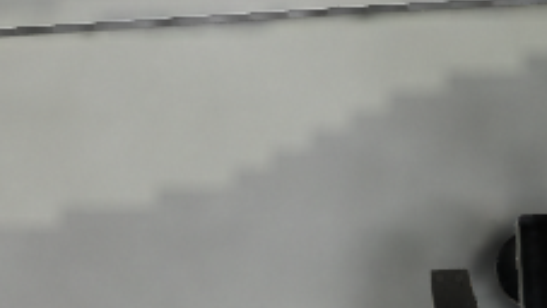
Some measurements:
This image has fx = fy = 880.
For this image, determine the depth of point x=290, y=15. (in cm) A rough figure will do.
Estimated at 27 cm.
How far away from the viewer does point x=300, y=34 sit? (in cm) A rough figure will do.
Roughly 26 cm.
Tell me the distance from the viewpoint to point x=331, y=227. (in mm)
About 234 mm.
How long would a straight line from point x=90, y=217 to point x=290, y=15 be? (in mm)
Estimated: 82 mm.
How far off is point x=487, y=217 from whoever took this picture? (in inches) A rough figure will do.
The depth is 9 in.
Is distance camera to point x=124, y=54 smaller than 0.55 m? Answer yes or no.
yes
